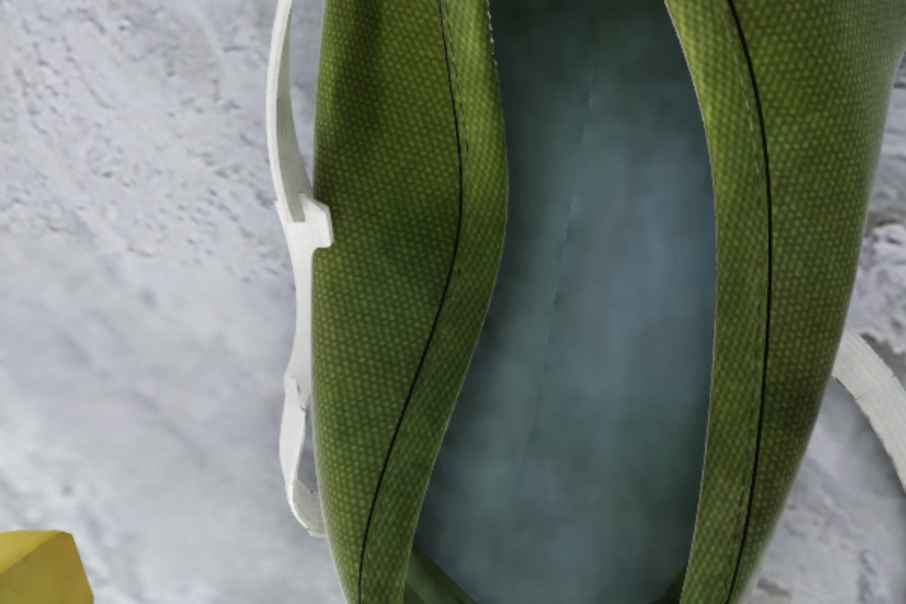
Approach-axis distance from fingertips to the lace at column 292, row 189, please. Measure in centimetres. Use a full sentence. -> Counting only the direction the gripper points, the lace at column 292, row 189 is ahead of the jaw tips by 3.9 cm.
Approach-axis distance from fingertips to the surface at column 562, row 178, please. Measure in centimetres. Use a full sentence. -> Counting only the direction the gripper points, the surface at column 562, row 178 is ahead of the jaw tips by 6.5 cm.
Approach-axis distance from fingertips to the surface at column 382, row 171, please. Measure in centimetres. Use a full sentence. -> Counting only the direction the gripper points, the surface at column 382, row 171 is ahead of the jaw tips by 4.5 cm.
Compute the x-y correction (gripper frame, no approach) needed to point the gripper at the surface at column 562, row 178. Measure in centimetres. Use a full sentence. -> To center the surface at column 562, row 178 on the tool axis, the gripper moves 0.8 cm right and 2.0 cm up.
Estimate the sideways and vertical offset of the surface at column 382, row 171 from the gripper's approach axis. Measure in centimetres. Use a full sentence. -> In the gripper's own frame, pointing the fingers straight at the surface at column 382, row 171 calls for a shift of 1.9 cm left and 2.9 cm up.
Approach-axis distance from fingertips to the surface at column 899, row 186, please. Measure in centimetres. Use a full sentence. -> Counting only the direction the gripper points, the surface at column 899, row 186 is ahead of the jaw tips by 8.0 cm.
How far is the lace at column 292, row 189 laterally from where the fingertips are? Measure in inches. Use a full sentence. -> To line the gripper up with the lace at column 292, row 189, it needs to move 1.2 in left.
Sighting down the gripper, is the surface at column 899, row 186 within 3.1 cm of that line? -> nope
